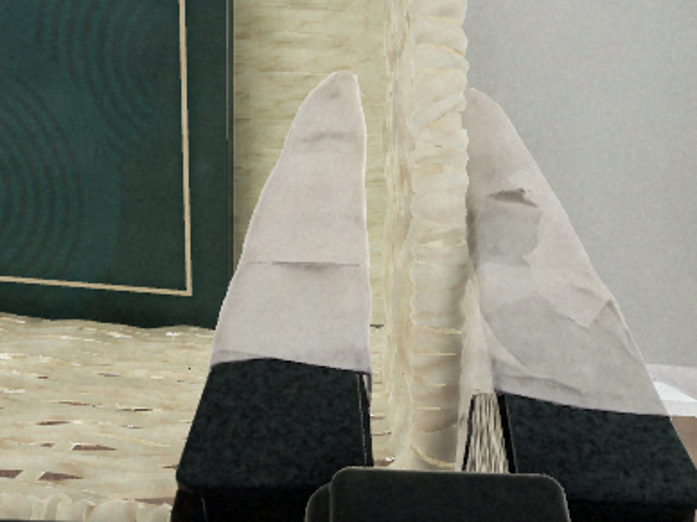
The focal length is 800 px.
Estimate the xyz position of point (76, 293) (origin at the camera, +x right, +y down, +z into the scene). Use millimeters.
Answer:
(-75, 9, 218)

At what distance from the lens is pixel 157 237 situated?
0.211 meters

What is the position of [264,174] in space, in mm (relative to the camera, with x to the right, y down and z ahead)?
(-24, -24, 225)

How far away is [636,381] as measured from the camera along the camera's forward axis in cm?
7.7

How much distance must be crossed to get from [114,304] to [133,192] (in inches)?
1.29

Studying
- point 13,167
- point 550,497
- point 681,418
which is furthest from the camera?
point 681,418

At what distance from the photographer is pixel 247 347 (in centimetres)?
7.8

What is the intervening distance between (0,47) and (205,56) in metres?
0.052

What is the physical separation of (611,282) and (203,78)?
0.414ft

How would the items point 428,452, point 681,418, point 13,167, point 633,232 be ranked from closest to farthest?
1. point 428,452
2. point 13,167
3. point 633,232
4. point 681,418

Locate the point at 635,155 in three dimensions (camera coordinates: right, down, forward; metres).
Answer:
(0.080, -0.030, 0.229)

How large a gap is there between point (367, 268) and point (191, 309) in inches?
5.43

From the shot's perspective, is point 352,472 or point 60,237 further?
point 60,237

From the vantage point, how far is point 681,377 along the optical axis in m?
0.527

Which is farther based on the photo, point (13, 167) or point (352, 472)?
point (13, 167)

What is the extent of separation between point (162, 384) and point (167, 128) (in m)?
0.072

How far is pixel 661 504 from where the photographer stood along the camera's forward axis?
0.068 meters

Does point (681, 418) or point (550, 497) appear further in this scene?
point (681, 418)

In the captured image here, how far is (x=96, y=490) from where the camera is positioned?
0.107 metres

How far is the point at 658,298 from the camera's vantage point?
230 millimetres

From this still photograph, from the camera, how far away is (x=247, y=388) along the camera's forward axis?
7.4 centimetres

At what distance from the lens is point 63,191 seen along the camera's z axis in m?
0.208
